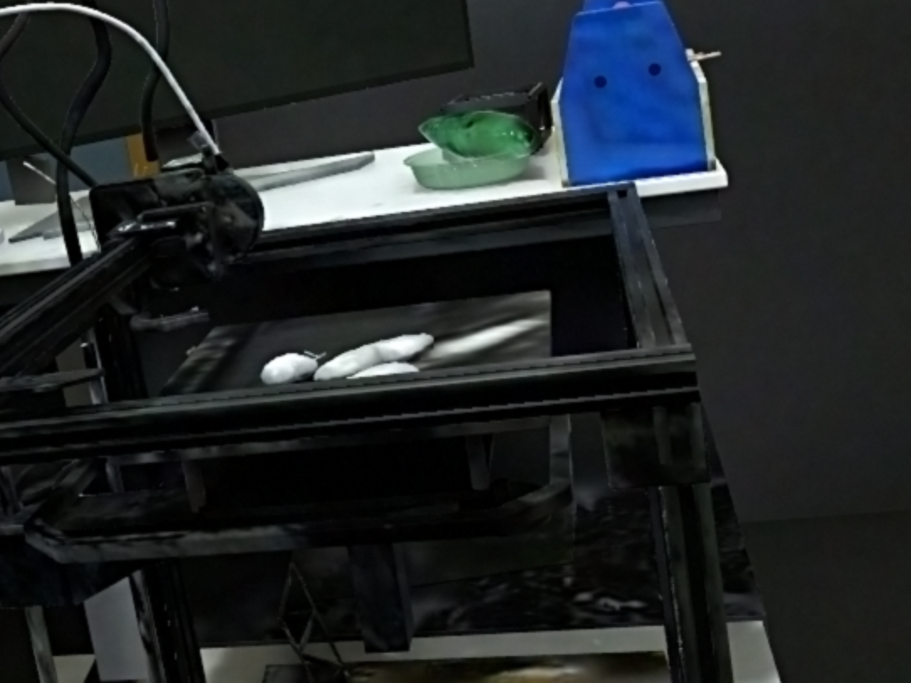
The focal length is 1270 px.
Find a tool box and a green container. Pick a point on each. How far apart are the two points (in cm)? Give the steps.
Tool box: pixel (646, 125), depth ≈ 93.6 cm
Green container: pixel (491, 153), depth ≈ 101.7 cm
Gap in the image plane ≈ 10.4 cm
Depth gap = 101.7 - 93.6 = 8.1 cm
Total distance = √(gap in the image plane² + depth gap²) = √(10.4² + 8.1²) = 13.2 cm
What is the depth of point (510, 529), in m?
0.534
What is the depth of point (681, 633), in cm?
55.7
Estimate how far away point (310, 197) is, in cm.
110.9
